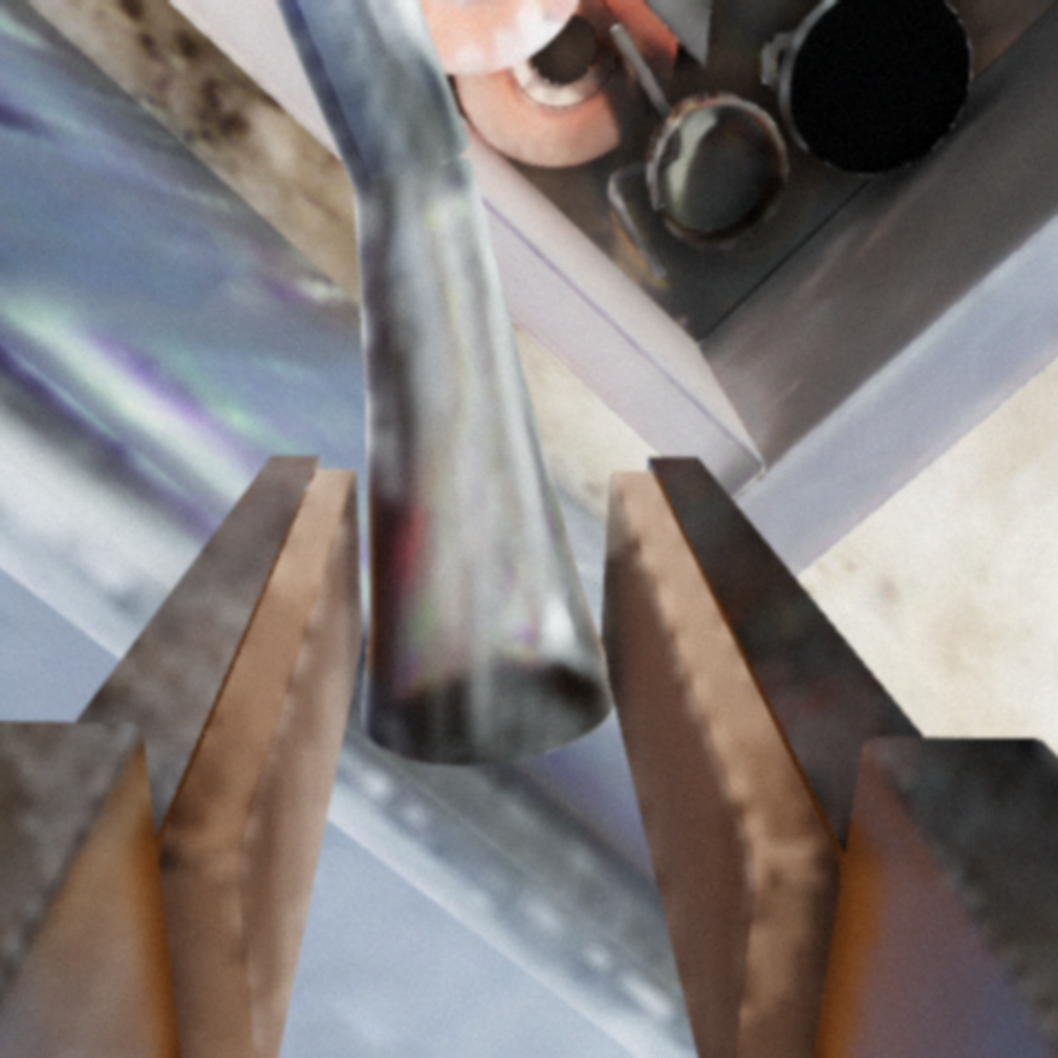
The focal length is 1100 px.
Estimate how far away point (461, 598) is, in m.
0.08
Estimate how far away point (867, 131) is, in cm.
25.2
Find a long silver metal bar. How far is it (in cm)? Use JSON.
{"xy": [474, 662], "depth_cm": 7.6}
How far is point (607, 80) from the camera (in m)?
0.27
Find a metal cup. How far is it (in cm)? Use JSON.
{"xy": [741, 159], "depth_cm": 27.0}
